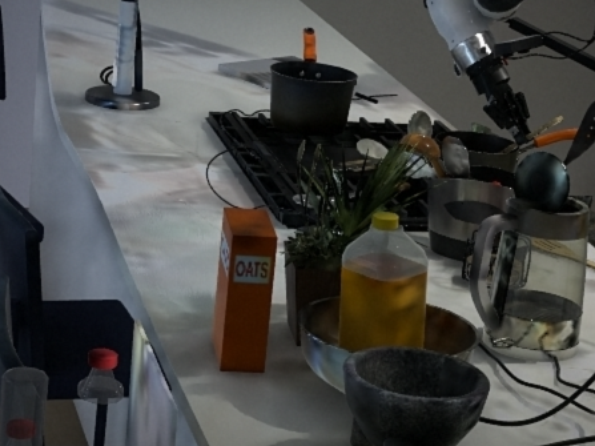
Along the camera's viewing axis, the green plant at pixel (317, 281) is 9.8 ft out.
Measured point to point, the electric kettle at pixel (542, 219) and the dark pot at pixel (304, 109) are 4.0 ft apart.
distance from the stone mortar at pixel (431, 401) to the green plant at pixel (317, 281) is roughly 1.6 ft
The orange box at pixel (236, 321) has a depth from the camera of 9.4 ft.
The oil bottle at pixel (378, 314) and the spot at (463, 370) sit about 0.7 ft from each other.
